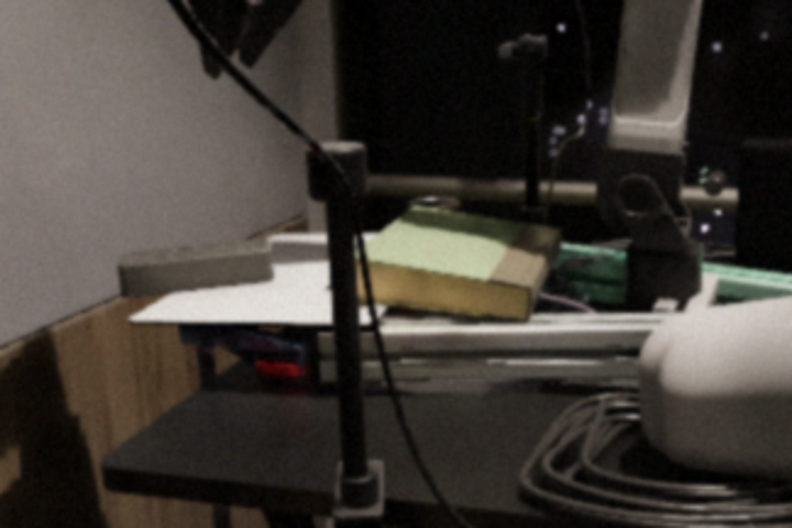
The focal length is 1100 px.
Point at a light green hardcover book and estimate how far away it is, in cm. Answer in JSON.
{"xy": [424, 275], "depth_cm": 81.8}
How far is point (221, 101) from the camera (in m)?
1.51
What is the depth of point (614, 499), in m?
0.62
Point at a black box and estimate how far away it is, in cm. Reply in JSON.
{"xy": [771, 243], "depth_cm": 95.3}
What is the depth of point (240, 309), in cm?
85.3
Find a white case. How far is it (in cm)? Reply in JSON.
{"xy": [715, 394], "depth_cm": 62.1}
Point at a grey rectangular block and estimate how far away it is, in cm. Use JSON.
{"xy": [257, 257], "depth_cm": 91.8}
